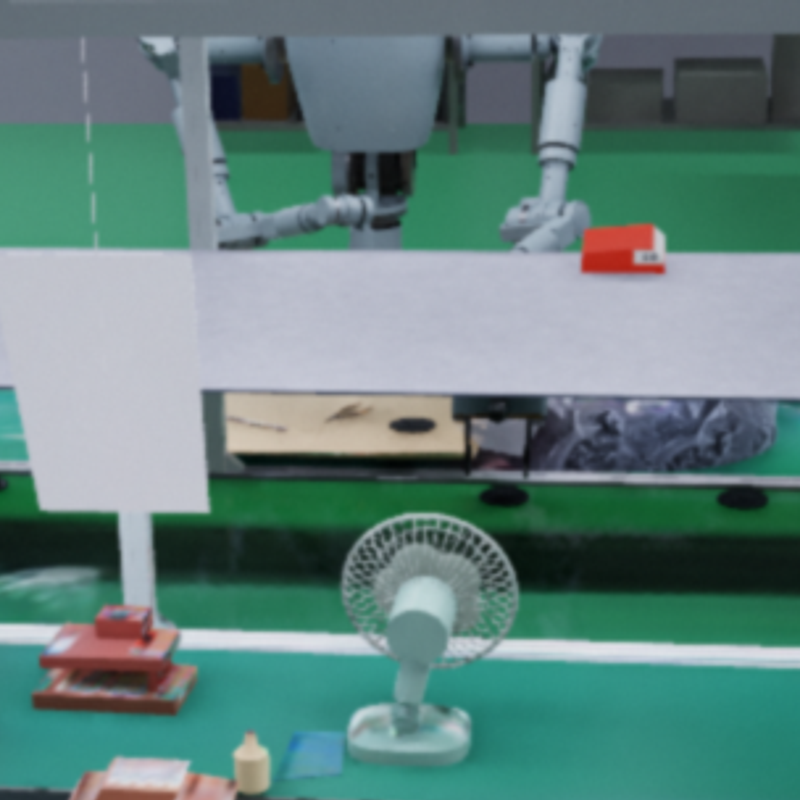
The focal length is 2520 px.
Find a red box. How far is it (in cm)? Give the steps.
Pixel: (632, 253)
Opposite edges: (582, 248), (665, 248)
Apparent span = 665 − 582 = 83 px
True span ≈ 13.1 cm
Distance = focal length × true span / apparent span = 2520 × 13.1 / 83 = 397.7 cm
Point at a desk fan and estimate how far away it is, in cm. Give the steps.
Pixel: (417, 732)
Opposite edges: (430, 513), (430, 765)
Apparent span = 765 − 513 = 252 px
True span ≈ 33.7 cm
Distance = focal length × true span / apparent span = 2520 × 33.7 / 252 = 337.0 cm
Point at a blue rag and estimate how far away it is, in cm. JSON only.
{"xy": [325, 759], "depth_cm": 337.8}
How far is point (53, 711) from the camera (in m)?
3.543
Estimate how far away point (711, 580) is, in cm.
387.2
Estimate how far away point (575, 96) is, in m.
4.492
